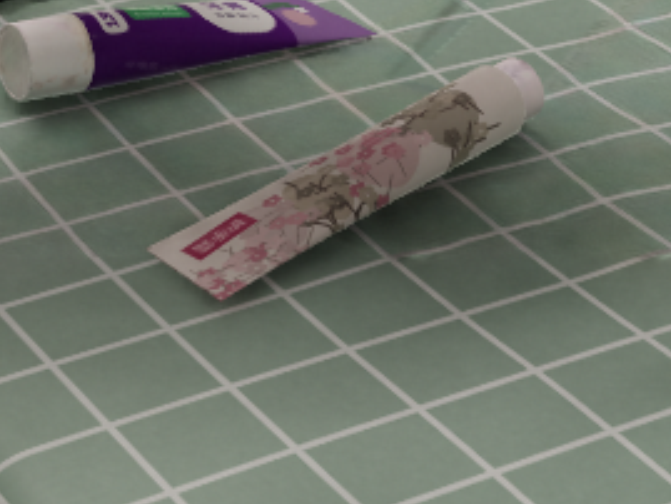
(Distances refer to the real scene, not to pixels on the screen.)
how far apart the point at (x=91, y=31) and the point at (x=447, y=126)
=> My estimate is 15.3 cm.
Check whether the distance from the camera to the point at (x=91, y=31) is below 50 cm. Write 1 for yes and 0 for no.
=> 0
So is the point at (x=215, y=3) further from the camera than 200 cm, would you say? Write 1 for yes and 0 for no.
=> 0
